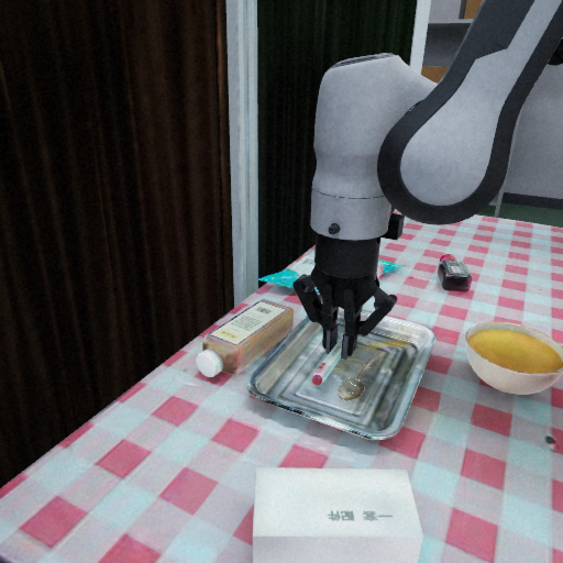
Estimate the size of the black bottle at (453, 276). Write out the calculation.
Actual size ≈ 5.9 cm
Edge pixels: (437, 276), (470, 276)
Size in pixels = 470 - 437 = 33 px
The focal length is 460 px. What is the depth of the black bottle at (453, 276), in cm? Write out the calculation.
Distance = focal length · actual size / size in pixels = 460 · 5.9 / 33 = 82.2 cm
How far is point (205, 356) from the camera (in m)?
0.576
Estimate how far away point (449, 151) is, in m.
0.350
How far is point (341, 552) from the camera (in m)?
0.349
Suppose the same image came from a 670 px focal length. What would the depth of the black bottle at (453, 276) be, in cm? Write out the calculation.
Distance = focal length · actual size / size in pixels = 670 · 5.9 / 33 = 119.8 cm
